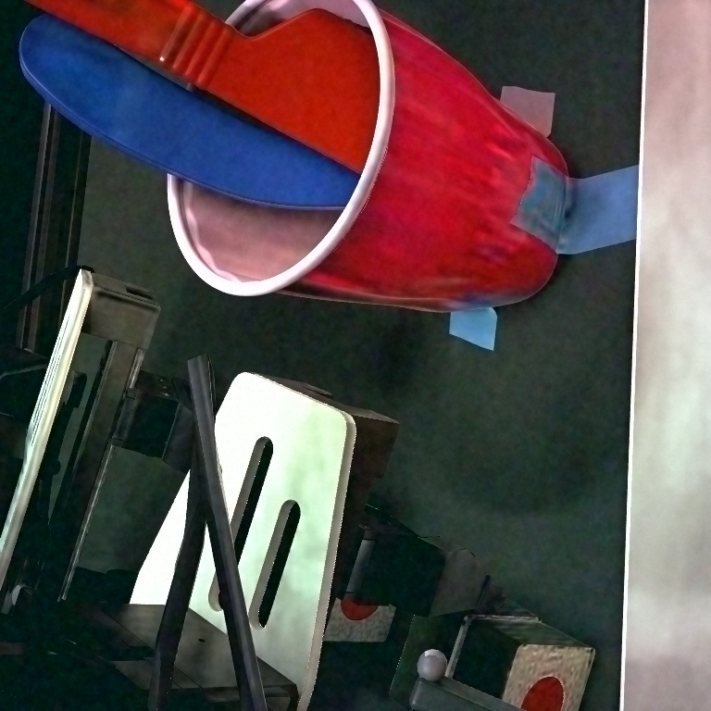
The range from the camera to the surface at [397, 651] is forty-six centimetres.
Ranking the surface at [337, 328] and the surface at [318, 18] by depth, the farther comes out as the surface at [337, 328].
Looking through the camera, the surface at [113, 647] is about twenty-eight centimetres away.
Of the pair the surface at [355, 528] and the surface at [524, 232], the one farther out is the surface at [524, 232].
